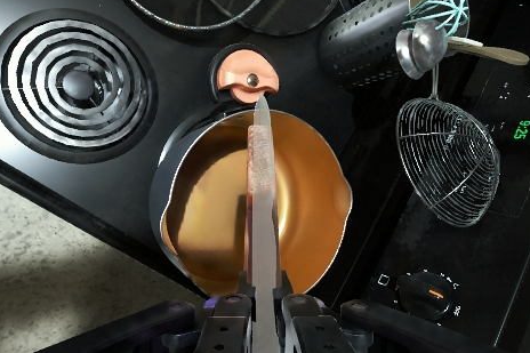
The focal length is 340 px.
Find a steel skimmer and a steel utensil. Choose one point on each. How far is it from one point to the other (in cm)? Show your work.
Steel skimmer: at (434, 91), depth ≈ 41.4 cm
Steel utensil: at (414, 58), depth ≈ 39.4 cm
Gap in the image plane ≈ 4.7 cm
Depth gap = 41.4 − 39.4 = 2.0 cm
Straight-line distance = √(gap in the image plane² + depth gap²) = √(4.7² + 2.0²) = 5.1 cm
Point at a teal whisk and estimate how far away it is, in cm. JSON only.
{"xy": [457, 16], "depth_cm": 36.5}
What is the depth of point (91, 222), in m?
0.418
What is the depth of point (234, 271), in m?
0.495
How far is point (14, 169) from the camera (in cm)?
39.0
